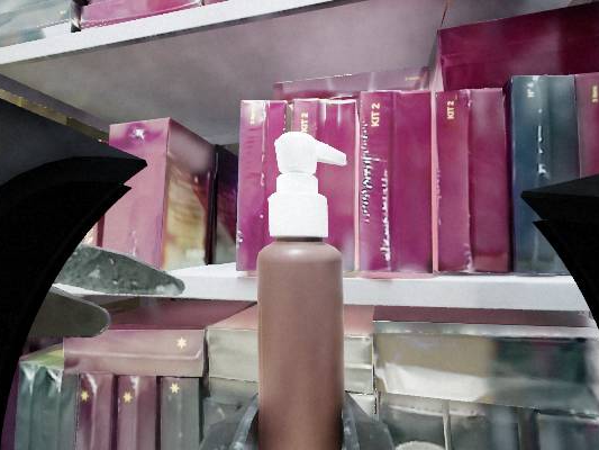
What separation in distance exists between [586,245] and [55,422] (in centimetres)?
61.6

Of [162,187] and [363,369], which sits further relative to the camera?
[162,187]

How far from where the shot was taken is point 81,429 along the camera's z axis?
41.4 cm

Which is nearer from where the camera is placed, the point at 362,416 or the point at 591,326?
the point at 362,416

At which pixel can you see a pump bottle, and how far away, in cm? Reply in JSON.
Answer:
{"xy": [315, 397], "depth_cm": 9.8}

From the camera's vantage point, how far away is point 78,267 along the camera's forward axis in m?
0.148

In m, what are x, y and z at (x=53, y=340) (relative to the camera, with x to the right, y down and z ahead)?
(-0.483, 0.227, 0.594)

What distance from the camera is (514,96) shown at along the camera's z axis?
296 mm

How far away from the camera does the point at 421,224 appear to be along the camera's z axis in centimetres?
30.4

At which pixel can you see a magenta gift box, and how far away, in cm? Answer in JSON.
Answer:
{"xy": [400, 141], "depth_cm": 31.6}

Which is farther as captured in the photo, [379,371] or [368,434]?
[379,371]

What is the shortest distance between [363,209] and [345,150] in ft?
0.246

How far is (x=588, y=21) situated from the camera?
11.82 inches

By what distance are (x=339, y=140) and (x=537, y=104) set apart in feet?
0.700

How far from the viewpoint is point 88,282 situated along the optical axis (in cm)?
14.8

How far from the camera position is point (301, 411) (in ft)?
0.318

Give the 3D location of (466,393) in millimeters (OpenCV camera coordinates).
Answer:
(187, 187, 307)

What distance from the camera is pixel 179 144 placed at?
429 mm

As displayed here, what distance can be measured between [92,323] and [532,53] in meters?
0.458
